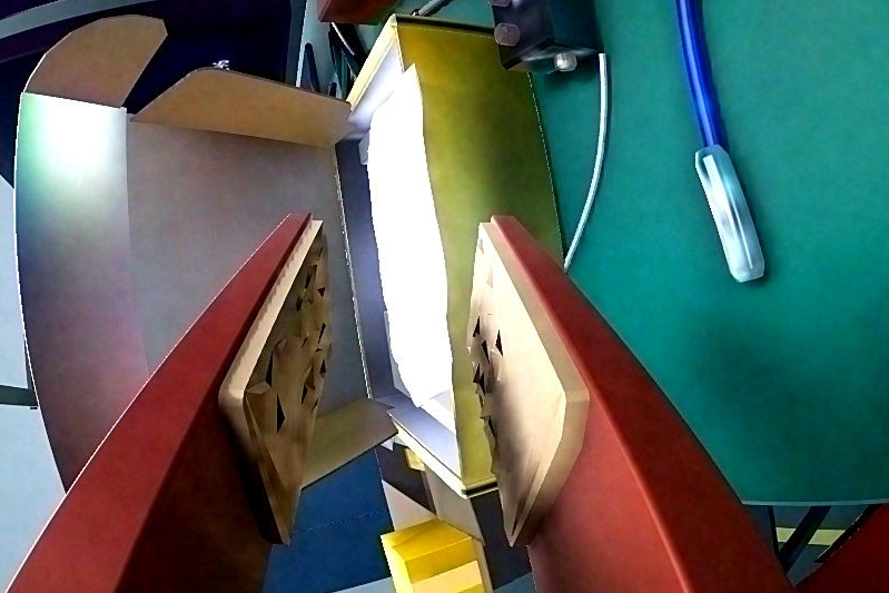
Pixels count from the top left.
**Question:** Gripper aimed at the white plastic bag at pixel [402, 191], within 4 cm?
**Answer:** yes

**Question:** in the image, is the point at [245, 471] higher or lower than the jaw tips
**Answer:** In the image, the point at [245, 471] appears lower than the jaw tips.

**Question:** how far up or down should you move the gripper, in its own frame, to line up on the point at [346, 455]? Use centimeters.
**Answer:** Go 15.8 cm down.

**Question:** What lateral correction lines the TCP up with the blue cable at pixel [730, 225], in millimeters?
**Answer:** It comes to 92 mm right.

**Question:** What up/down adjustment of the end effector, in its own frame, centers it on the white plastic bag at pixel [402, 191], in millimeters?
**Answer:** Move 17 mm down.

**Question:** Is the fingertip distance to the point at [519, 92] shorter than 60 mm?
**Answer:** no

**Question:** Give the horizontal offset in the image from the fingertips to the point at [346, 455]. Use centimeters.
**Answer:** Looks like 2.9 cm left.

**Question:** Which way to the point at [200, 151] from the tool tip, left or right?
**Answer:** Left, I think.

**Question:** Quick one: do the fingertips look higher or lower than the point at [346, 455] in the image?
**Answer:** The fingertips are higher in the image.

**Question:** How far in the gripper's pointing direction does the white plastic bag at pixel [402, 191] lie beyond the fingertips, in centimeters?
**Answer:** 12.1 cm ahead.

